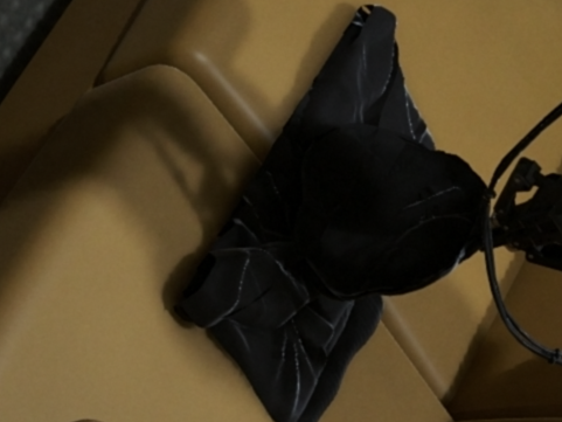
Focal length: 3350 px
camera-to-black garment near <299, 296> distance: 316 centimetres
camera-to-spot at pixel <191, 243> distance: 313 centimetres
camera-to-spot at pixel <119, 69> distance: 329 centimetres
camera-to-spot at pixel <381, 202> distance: 324 centimetres
